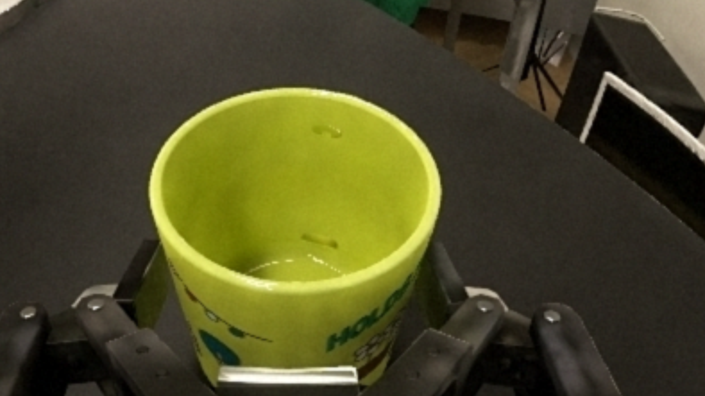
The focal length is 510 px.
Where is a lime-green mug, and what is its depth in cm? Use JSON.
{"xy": [285, 242], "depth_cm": 23.2}
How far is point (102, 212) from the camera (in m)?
0.26
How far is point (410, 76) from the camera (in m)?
0.37
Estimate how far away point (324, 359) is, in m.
0.14
